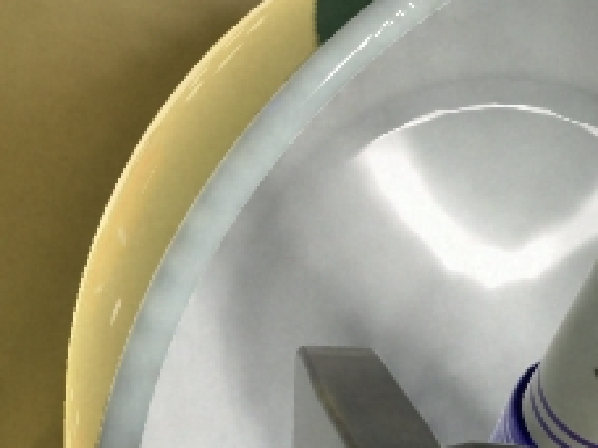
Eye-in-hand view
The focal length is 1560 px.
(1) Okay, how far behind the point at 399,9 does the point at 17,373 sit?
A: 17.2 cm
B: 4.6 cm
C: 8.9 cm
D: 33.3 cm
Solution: C
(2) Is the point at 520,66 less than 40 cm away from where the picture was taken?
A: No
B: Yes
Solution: B
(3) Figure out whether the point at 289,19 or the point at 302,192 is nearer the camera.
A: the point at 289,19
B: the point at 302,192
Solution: A
